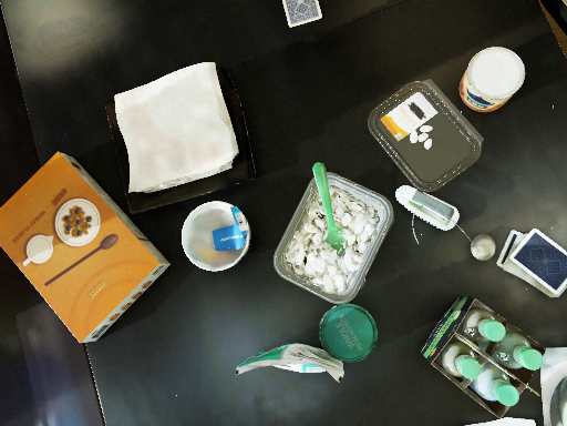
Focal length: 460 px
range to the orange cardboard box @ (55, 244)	81 centimetres.
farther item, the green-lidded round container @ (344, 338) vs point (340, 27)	Point (340, 27).
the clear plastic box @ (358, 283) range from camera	71 centimetres.
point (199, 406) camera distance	78 centimetres.
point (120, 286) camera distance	78 centimetres.
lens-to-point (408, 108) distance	80 centimetres.
